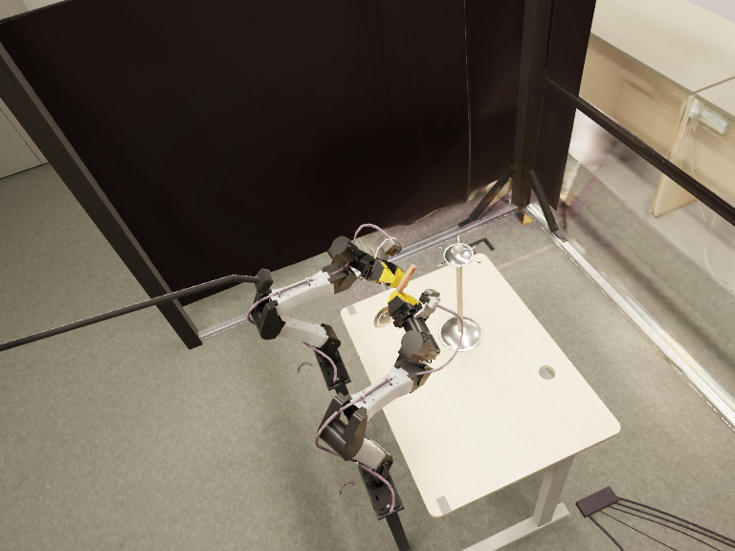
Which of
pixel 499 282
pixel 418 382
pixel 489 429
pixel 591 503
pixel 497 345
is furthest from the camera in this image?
pixel 591 503

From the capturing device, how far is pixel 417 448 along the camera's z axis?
5.134ft

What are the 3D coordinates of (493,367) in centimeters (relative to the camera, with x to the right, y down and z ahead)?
(40.5, 29.7, 169.9)

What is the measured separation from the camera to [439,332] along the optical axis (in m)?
1.813

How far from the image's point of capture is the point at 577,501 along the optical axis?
206.0 centimetres

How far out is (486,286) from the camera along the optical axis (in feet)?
6.284

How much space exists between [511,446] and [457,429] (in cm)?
16.0

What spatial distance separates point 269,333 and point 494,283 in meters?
0.860

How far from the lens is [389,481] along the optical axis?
58.94 inches

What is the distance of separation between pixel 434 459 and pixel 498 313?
56.4cm

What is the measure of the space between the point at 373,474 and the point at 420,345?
39.1cm

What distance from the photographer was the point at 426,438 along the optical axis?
5.183 ft

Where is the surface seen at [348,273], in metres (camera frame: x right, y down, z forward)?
(-0.054, -0.007, 1.521)

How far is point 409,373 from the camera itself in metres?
1.306

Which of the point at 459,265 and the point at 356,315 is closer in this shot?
the point at 459,265

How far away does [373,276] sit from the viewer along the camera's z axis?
1.423 meters

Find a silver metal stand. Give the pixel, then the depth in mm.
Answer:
[457,251], 1480 mm

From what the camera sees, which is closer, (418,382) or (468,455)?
(418,382)
